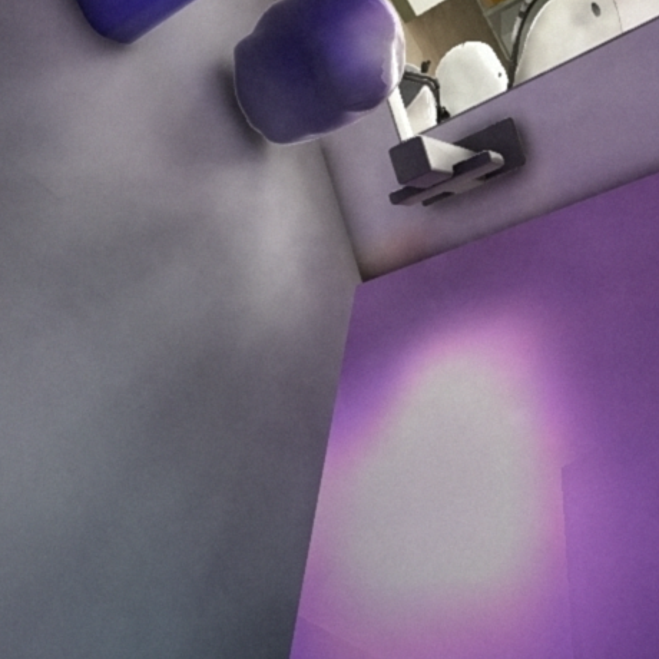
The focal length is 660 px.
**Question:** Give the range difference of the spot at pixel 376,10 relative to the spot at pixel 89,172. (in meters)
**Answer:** approx. 0.041 m

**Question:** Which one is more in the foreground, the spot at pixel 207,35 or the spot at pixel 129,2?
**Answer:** the spot at pixel 129,2

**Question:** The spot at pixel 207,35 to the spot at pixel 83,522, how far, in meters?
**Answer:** approx. 0.226 m

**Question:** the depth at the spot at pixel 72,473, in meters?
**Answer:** approx. 0.194 m

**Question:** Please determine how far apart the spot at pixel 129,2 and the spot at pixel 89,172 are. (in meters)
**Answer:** approx. 0.064 m

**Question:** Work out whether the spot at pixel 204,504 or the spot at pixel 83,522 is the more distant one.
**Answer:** the spot at pixel 204,504

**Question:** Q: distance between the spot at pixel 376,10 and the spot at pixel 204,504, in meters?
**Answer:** approx. 0.206 m

